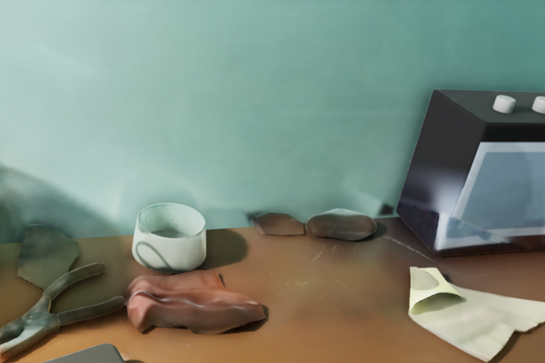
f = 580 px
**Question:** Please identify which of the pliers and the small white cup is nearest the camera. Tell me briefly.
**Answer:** It's the pliers.

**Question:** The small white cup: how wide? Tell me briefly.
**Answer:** Maybe 5.9 centimetres.

